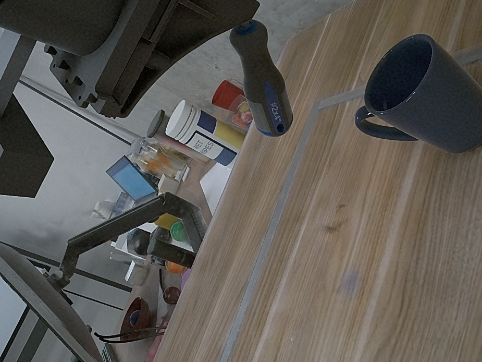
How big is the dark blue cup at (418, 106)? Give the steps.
Real size ≈ 12.1 cm
Endpoints: (376, 64), (464, 152)
Size in the image = √((464 − 376)² + (152 − 64)²) = 124 px
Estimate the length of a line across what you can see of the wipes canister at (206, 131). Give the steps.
Real size ≈ 10.3 cm
Endpoints: (196, 151), (215, 117)
Size in the image = √((215 − 196)² + (151 − 117)²) = 39 px
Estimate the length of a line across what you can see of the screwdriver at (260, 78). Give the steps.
Real size ≈ 3.1 cm
Endpoints: (242, 85), (280, 72)
Size in the image = √((280 − 242)² + (85 − 72)²) = 40 px
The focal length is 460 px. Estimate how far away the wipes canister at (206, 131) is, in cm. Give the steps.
Depth = focal length × real size / size in the image = 460 × 10.3 / 39 = 121.5 cm
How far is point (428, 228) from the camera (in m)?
0.455
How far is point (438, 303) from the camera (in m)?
0.407
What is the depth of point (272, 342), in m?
0.583
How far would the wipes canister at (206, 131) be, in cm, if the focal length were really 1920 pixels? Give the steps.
Depth = focal length × real size / size in the image = 1920 × 10.3 / 39 = 507.1 cm
